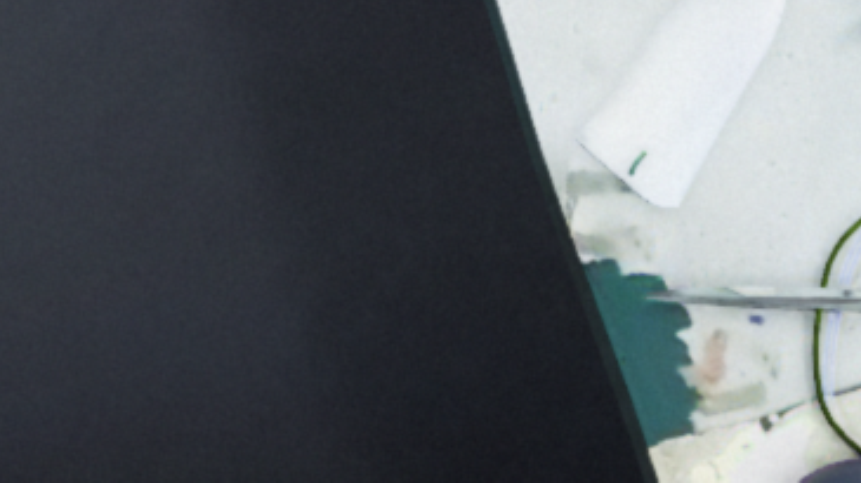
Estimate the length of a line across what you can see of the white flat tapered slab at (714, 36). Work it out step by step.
Real size ≈ 4.4 cm
Opposite edges: (675, 9), (757, 67)
Apparent size = √((757 - 675)² + (67 - 9)²) = 100 px
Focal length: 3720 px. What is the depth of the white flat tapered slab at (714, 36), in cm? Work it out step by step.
Depth = focal length · real size / apparent size = 3720 · 4.4 / 100 = 163.7 cm
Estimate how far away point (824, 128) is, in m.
1.618
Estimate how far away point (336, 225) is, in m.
2.367
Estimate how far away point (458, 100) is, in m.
2.394
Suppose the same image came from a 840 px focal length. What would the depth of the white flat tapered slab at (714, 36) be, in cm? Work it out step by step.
Depth = focal length · real size / apparent size = 840 · 4.4 / 100 = 37.0 cm
